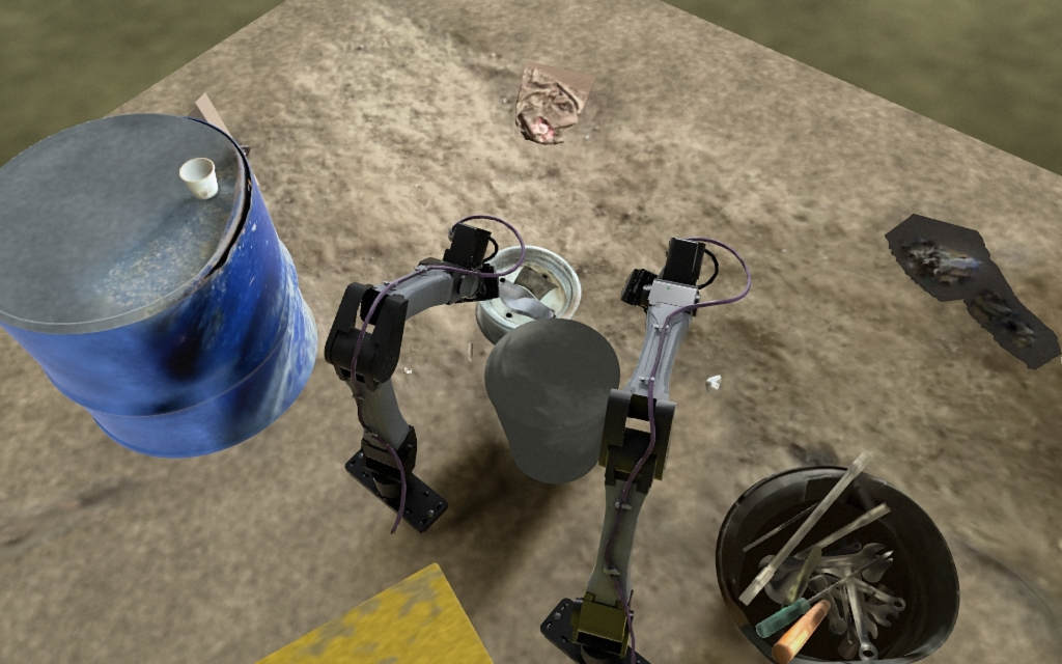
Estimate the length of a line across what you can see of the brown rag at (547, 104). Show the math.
Physical size: about 16.2 cm
Edge pixels: (517, 97), (580, 113)
Size in the image = sqrt((580 - 517)^2 + (113 - 97)^2) = 65 px
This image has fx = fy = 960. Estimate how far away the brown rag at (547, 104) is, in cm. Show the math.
Depth = focal length * physical size / size in the image = 960 * 16.2 / 65 = 239.3 cm
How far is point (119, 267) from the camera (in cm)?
140.5
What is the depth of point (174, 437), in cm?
169.3
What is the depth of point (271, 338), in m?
1.64
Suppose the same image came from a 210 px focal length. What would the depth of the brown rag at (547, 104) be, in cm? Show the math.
Depth = focal length * physical size / size in the image = 210 * 16.2 / 65 = 52.3 cm
